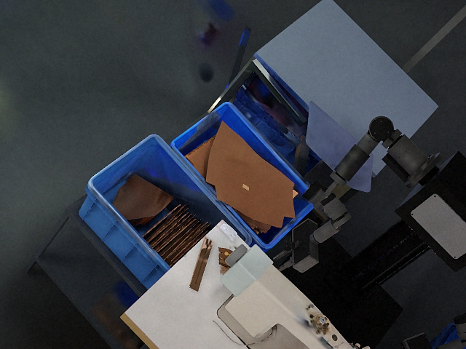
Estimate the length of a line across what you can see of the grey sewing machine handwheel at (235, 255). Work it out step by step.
Actual size ≈ 7.6 cm
Edges: (227, 264), (245, 246)
Size in pixels = √((245 − 227)² + (264 − 246)²) = 25 px
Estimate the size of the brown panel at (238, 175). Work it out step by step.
Actual size ≈ 35.5 cm
Edges: (210, 151), (285, 216)
Size in pixels = √((285 − 210)² + (216 − 151)²) = 99 px
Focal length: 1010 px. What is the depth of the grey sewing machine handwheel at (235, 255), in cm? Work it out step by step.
Distance from the camera = focal length × actual size ÷ size in pixels = 1010 × 7.6 ÷ 25 = 307.0 cm
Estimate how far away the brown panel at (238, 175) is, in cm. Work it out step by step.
Distance from the camera = focal length × actual size ÷ size in pixels = 1010 × 35.5 ÷ 99 = 362.2 cm
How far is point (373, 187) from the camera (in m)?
4.940
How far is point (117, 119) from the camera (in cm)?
439.9
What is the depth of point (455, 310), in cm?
477.8
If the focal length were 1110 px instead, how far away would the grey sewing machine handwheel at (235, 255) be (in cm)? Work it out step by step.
Distance from the camera = focal length × actual size ÷ size in pixels = 1110 × 7.6 ÷ 25 = 337.4 cm
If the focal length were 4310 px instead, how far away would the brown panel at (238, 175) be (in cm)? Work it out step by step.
Distance from the camera = focal length × actual size ÷ size in pixels = 4310 × 35.5 ÷ 99 = 1545.5 cm
